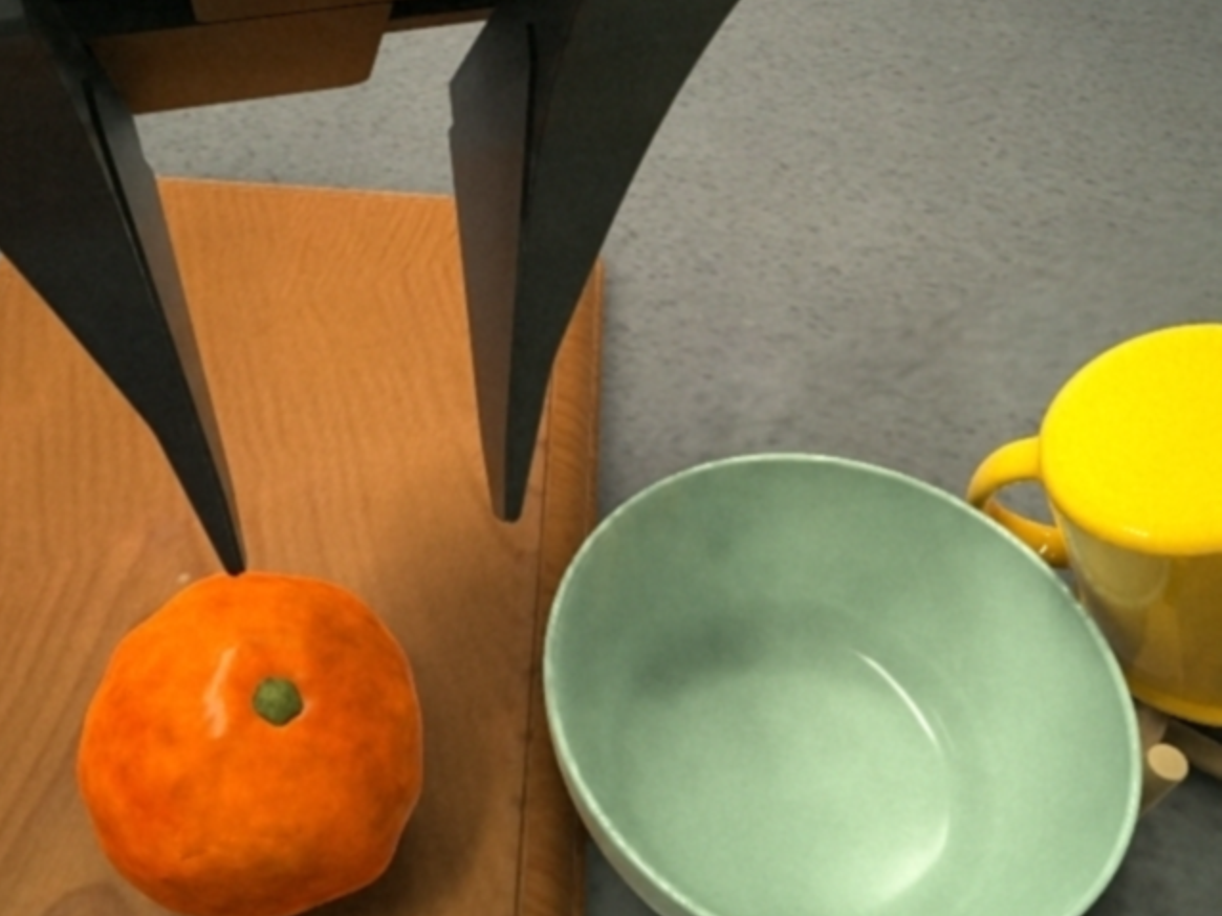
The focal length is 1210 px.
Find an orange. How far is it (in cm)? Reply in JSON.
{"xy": [270, 689], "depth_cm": 23.6}
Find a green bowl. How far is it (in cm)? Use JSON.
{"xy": [771, 622], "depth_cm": 34.9}
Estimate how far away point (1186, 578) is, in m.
0.26
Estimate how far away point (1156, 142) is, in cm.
52.4
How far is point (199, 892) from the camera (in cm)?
23.9
